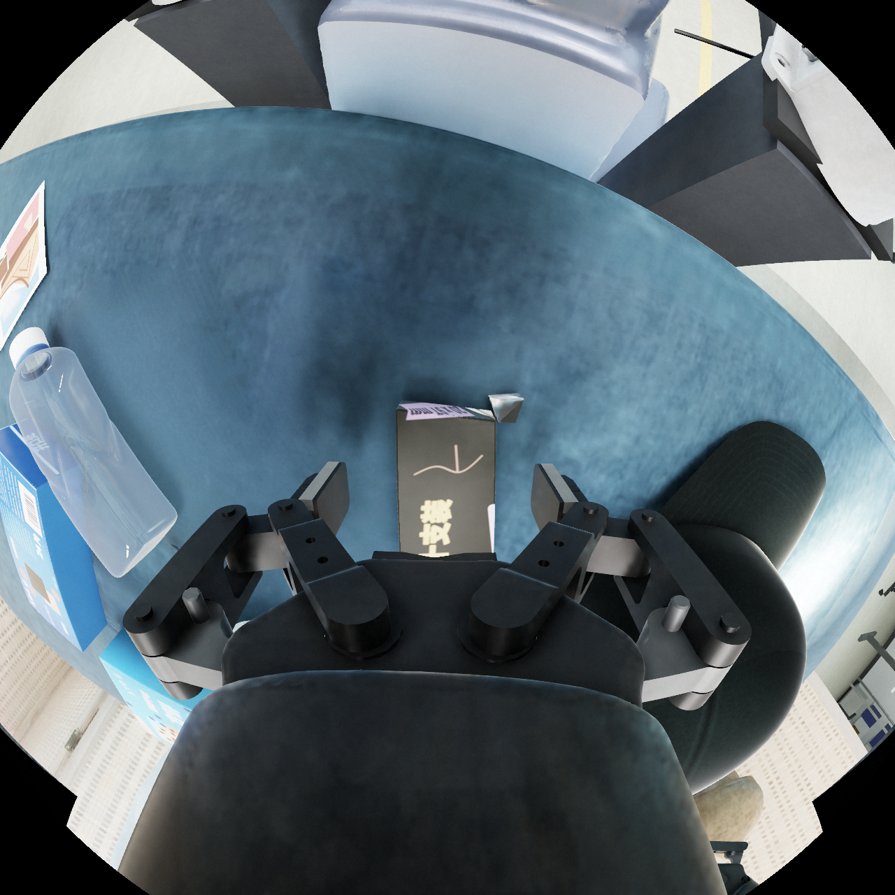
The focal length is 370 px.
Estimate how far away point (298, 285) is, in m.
0.154
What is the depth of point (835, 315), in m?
0.790
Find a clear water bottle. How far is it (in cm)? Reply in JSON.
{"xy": [87, 439], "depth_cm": 14.1}
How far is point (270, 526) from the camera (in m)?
0.104
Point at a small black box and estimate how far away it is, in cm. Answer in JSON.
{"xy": [451, 505], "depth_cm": 16.8}
